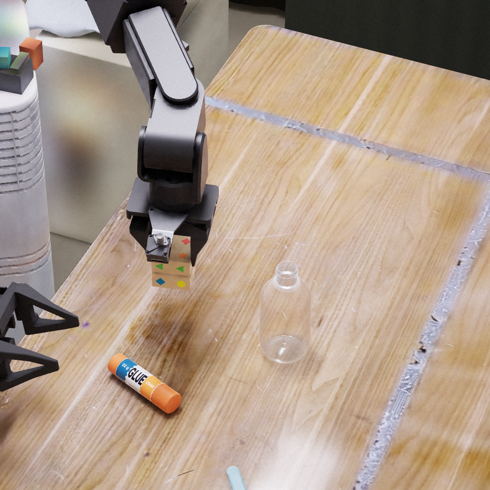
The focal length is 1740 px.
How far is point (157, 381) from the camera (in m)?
2.087
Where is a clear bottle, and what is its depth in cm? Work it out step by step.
Position in the image: (292, 332)
Endpoints: (259, 311), (311, 312)
Span in pixels = √((311 − 259)² + (312 − 311)²) = 52 px
True span ≈ 6.3 cm
Depth = focal length × true span ÷ span in pixels = 1740 × 6.3 ÷ 52 = 210.8 cm
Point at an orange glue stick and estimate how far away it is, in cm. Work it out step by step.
Position in the image: (133, 373)
Endpoints: (127, 385), (140, 367)
Span in pixels = √((140 − 127)² + (385 − 367)²) = 22 px
True span ≈ 2.7 cm
Depth = focal length × true span ÷ span in pixels = 1740 × 2.7 ÷ 22 = 213.5 cm
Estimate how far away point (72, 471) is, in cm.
201.4
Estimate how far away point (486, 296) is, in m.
2.241
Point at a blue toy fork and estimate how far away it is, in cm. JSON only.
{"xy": [231, 470], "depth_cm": 201.4}
